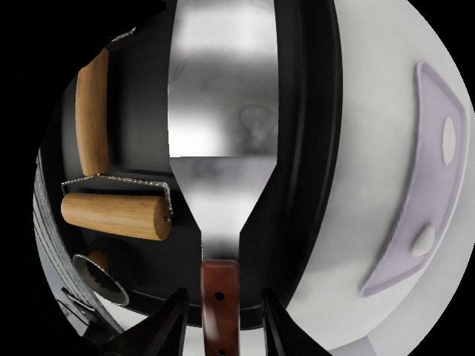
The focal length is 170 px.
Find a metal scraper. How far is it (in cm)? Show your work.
Position in the image: (213, 117)
Endpoints: (176, 178), (269, 178)
Apparent size = 269 − 176 = 93 px
Real size ≈ 5.7 cm
Distance from the camera = focal length × real size ÷ apparent size = 170 × 5.7 ÷ 93 = 10.4 cm
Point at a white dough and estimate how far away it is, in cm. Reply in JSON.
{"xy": [415, 244], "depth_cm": 12.7}
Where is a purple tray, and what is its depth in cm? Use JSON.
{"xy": [419, 202], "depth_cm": 11.8}
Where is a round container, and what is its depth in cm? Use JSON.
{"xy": [110, 271], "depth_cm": 10.0}
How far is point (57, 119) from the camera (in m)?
0.088
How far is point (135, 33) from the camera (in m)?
0.077
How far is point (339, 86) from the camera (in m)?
0.070
